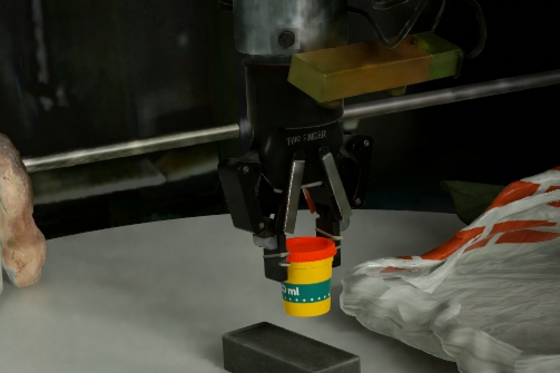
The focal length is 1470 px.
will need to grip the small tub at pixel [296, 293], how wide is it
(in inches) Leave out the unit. 1.5
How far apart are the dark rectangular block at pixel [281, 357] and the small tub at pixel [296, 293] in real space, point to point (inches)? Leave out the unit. 2.1
